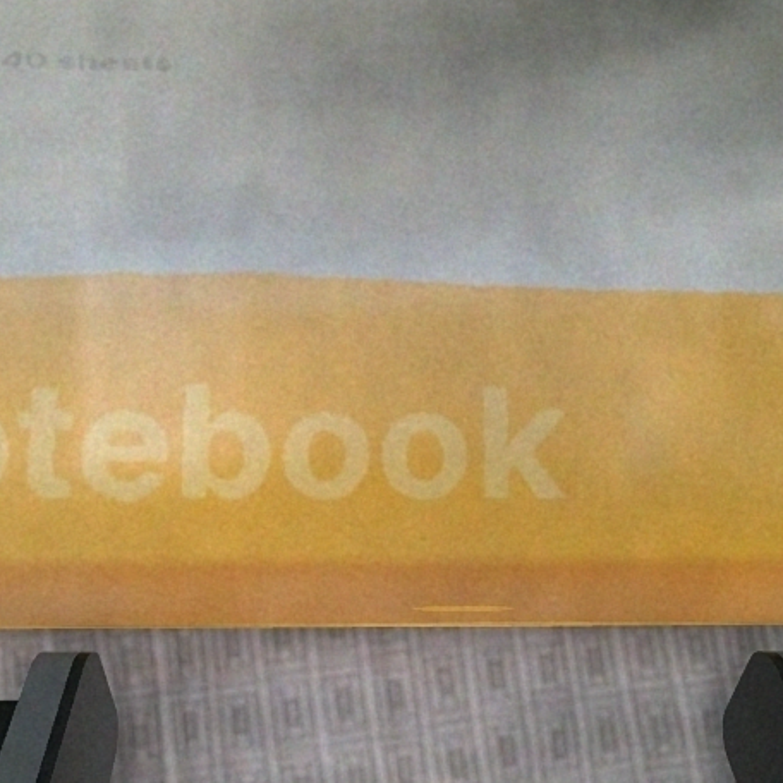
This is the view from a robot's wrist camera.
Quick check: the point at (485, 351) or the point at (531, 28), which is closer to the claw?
point at (485, 351)

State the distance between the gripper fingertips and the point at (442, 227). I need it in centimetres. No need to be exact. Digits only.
6

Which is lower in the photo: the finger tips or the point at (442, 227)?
the finger tips

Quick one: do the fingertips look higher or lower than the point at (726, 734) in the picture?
higher

